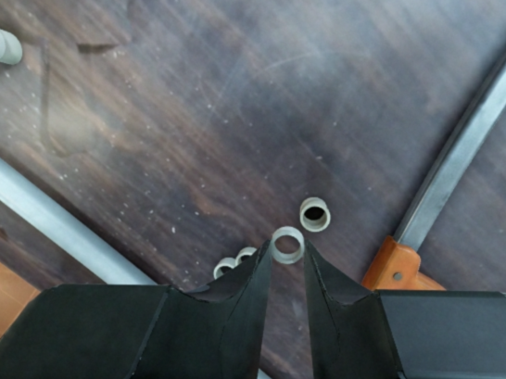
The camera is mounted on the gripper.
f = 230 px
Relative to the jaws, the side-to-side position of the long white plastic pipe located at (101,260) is fifteen centimetres left.
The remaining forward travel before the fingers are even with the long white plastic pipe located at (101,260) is one centimetre.
